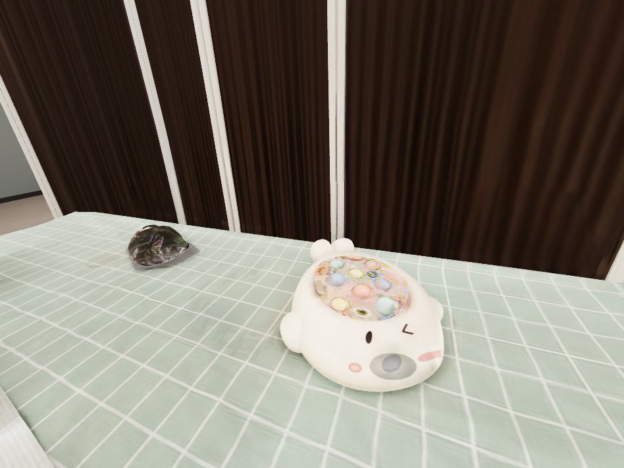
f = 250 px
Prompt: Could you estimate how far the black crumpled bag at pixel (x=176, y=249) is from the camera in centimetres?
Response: Roughly 52.4cm

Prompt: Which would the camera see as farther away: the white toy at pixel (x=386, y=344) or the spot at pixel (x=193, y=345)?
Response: The spot at pixel (x=193, y=345)

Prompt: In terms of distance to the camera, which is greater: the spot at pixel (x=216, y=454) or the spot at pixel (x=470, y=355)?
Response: The spot at pixel (x=470, y=355)

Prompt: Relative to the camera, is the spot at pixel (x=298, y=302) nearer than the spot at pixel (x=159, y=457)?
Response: No

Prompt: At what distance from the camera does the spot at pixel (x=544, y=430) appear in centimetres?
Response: Roughly 23.3cm

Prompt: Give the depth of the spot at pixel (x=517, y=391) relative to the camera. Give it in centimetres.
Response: Roughly 26.5cm

